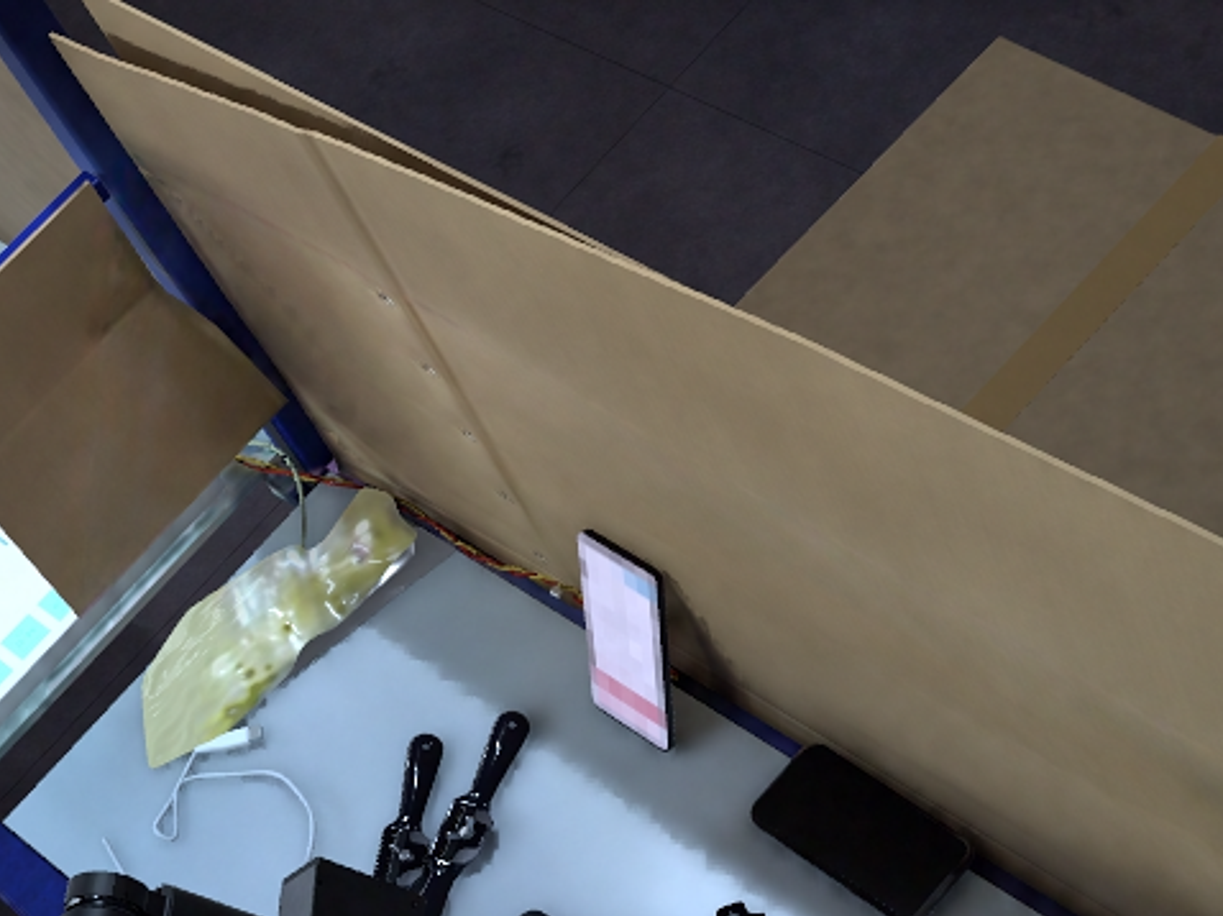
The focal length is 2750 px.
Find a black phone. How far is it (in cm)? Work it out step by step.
Location: (912, 866)
Edge pixels: (830, 880), (892, 790)
Size in the image = √((892 − 830)² + (880 − 790)²) = 109 px
Actual size ≈ 7.7 cm
Depth = focal length × actual size ÷ size in the image = 2750 × 7.7 ÷ 109 = 194.3 cm
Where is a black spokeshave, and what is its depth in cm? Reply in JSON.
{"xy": [469, 814], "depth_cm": 198.9}
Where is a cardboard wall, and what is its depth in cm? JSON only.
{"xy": [449, 356], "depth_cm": 183.8}
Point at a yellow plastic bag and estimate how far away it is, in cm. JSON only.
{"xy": [234, 674], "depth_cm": 212.8}
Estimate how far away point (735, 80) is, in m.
3.42
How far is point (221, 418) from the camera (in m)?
2.13
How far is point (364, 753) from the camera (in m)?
2.07
